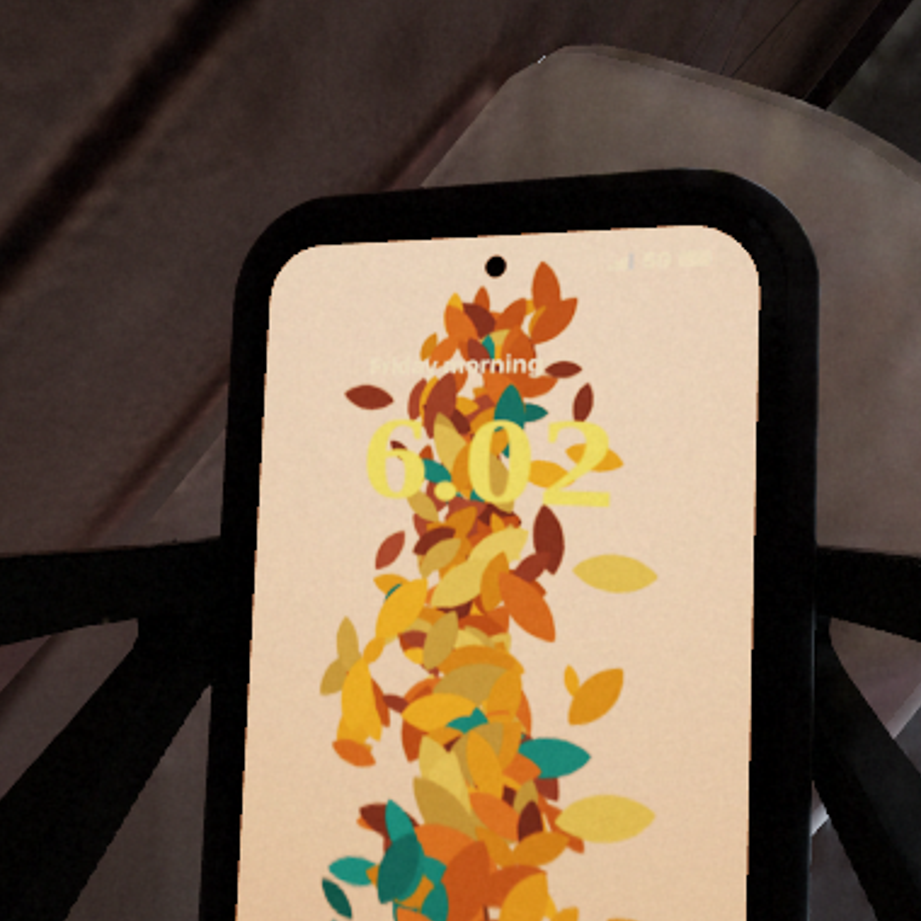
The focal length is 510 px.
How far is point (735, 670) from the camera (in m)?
0.061
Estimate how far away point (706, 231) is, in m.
0.064
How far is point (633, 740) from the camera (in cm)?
6.3
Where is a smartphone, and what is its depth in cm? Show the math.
Pixel: (539, 762)
Edge pixels: (218, 600), (813, 611)
Apparent size = √((813 − 218)² + (611 − 600)²) = 595 px
Physical size ≈ 8.2 cm
Distance from the camera = focal length × physical size / apparent size = 510 × 8.2 / 595 = 7.0 cm
